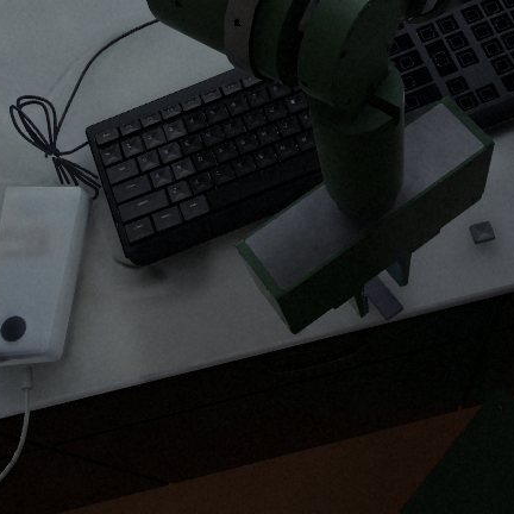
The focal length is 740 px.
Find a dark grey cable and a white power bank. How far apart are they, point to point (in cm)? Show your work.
Dark grey cable: pixel (55, 123), depth: about 63.2 cm
White power bank: pixel (32, 308), depth: about 58.2 cm
Difference across the image: about 15.6 cm
Depth difference = 63.2 - 58.2 = 5.0 cm
Distance = sqrt(difference across the image^2 + depth difference^2) = sqrt(15.6^2 + 5.0^2) = 16.4 cm
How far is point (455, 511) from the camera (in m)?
0.98
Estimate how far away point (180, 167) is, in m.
0.62
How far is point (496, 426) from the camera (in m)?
1.01
